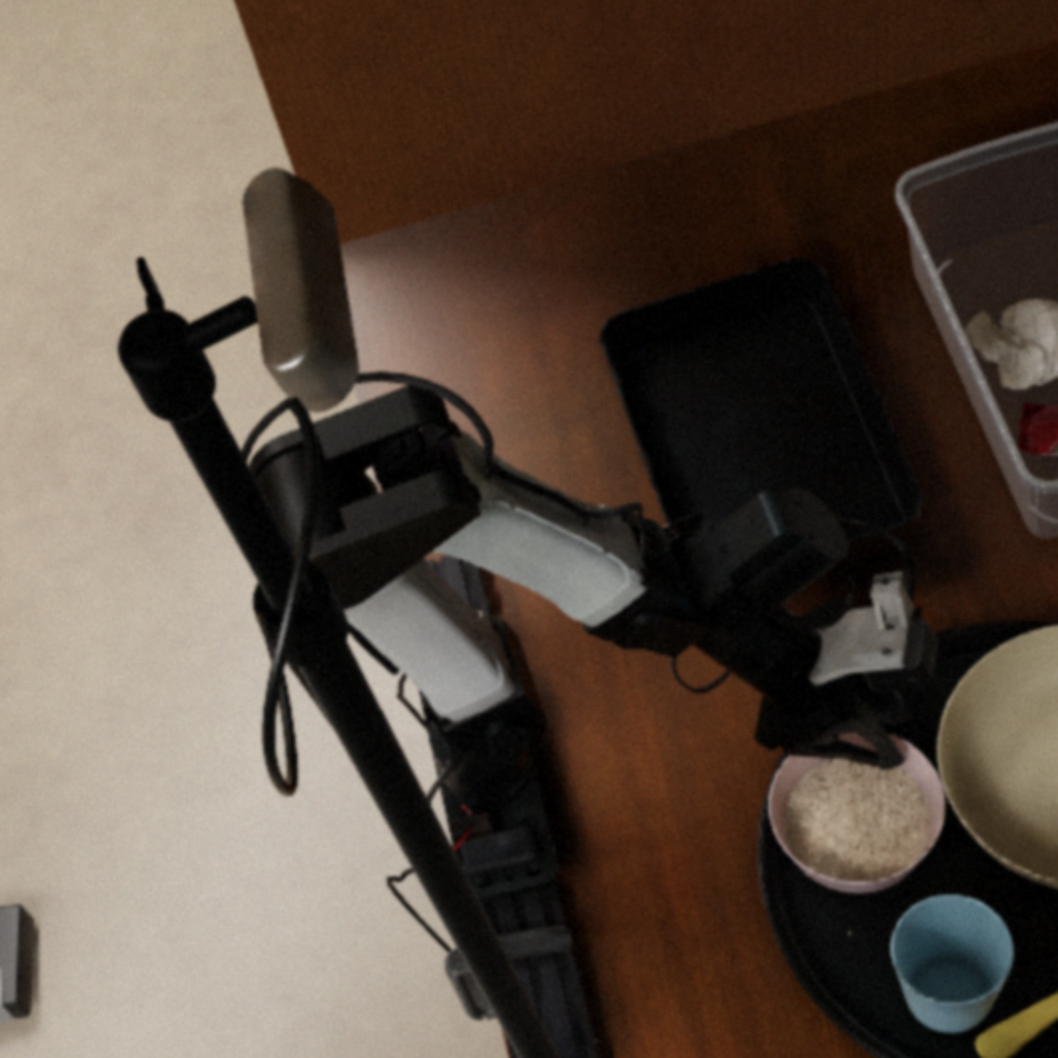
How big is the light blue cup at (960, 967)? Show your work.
Actual size ≈ 7.6 cm
Edges: (892, 933), (1002, 988)
Size in pixels = √((1002 − 892)² + (988 − 933)²) = 123 px
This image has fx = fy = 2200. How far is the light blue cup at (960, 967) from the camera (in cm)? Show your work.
Depth = focal length × actual size / size in pixels = 2200 × 7.6 / 123 = 135.9 cm
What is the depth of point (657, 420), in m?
1.762
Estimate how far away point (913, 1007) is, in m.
1.459
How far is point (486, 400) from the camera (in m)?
1.811
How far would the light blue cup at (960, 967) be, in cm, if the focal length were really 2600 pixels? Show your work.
Depth = focal length × actual size / size in pixels = 2600 × 7.6 / 123 = 160.7 cm
